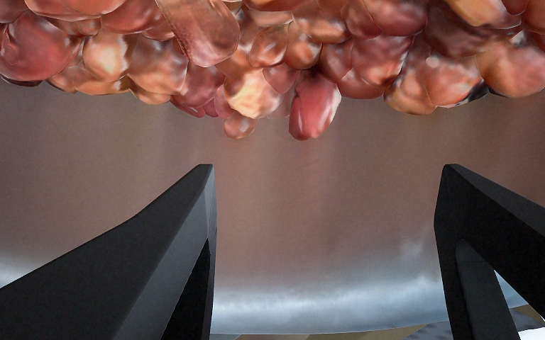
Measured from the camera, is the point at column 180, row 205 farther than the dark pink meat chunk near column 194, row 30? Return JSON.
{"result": false}
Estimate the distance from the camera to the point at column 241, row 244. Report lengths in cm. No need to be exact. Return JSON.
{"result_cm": 26}
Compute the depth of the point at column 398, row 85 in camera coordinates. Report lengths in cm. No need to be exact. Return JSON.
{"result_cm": 27}
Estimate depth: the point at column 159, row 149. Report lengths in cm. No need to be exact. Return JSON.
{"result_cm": 29}
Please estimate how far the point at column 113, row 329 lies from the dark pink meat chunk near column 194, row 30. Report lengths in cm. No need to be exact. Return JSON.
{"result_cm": 19}
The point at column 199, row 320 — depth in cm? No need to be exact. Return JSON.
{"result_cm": 11}
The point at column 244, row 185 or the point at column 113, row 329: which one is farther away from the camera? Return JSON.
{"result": "point at column 244, row 185"}
